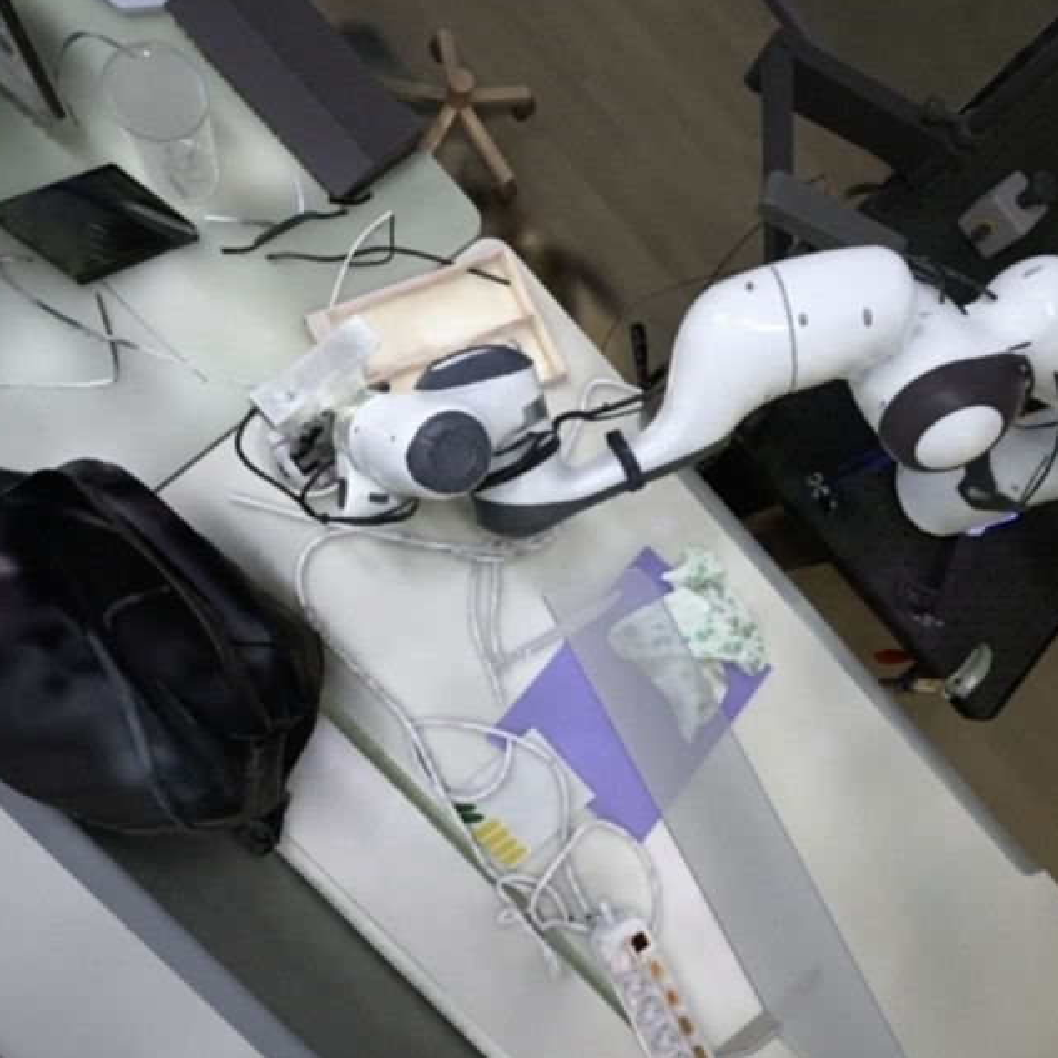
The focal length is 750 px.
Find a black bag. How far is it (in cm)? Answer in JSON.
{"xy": [115, 691], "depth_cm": 46.4}
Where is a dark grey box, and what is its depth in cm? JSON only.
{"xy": [269, 7], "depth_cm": 92.6}
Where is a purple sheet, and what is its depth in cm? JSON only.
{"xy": [619, 800], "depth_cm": 100.7}
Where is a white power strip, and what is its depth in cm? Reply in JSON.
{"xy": [649, 990], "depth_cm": 95.6}
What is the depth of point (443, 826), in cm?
105.6
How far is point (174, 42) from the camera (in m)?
0.95
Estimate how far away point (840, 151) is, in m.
2.06
